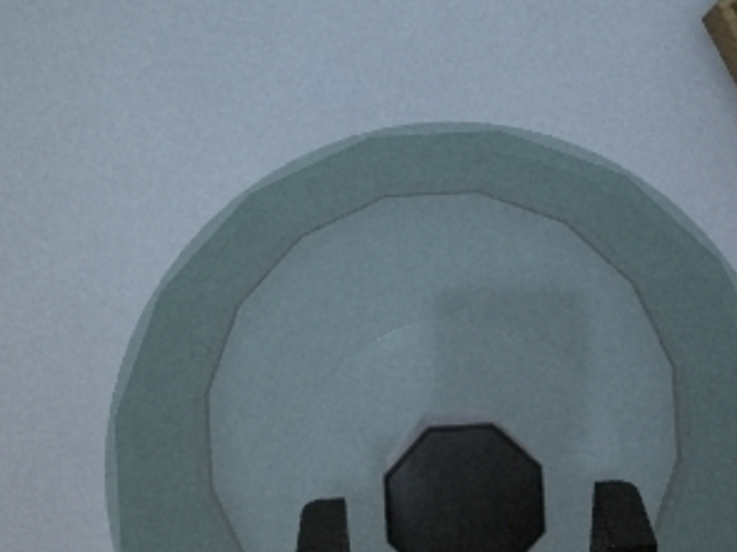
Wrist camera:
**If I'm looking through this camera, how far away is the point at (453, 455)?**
Approx. 17.7 cm.

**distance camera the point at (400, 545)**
Approx. 17.7 cm.

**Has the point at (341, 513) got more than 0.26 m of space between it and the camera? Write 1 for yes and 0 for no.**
0

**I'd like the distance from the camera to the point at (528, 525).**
Approx. 17.6 cm.

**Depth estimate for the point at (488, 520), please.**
Approx. 17.6 cm.

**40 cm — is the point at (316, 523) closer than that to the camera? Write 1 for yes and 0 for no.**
1

